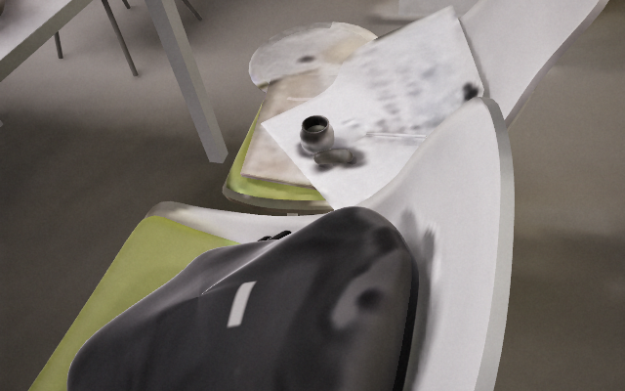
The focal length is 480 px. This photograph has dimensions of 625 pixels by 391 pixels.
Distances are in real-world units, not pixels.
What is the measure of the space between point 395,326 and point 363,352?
0.119ft

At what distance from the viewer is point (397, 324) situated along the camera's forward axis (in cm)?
37.0

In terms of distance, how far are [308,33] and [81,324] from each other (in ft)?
2.610

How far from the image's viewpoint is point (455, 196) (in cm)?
42.9

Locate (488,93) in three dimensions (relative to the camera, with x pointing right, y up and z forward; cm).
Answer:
(32.0, 18.5, 86.8)

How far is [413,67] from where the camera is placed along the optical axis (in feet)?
3.212

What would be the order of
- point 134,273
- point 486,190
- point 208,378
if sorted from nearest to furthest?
point 486,190 → point 208,378 → point 134,273

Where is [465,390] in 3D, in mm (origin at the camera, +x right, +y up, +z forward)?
(88, -113, 277)

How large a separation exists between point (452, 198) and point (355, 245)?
0.099 metres

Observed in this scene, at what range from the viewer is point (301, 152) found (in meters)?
0.871

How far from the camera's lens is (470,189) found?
0.405 metres

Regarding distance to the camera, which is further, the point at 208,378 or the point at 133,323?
the point at 133,323

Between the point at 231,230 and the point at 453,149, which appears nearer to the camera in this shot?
the point at 453,149

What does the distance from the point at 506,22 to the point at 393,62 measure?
0.750 feet

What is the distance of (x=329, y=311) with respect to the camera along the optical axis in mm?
380

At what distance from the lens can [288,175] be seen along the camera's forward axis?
84.1cm

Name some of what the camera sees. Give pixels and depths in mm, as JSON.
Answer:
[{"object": "ink jar", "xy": [314, 136], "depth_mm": 830}, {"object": "small flat board", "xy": [263, 156], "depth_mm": 880}]

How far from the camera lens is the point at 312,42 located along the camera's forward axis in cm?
111.8
